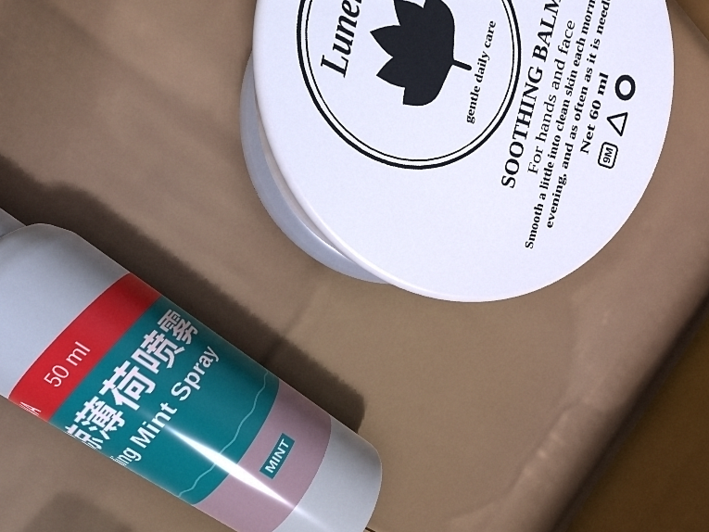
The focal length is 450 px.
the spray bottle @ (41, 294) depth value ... 8.9cm.
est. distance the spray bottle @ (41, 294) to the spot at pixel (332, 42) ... 7.2cm.
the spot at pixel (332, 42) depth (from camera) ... 6.1cm.
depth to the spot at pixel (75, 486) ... 12.5cm.
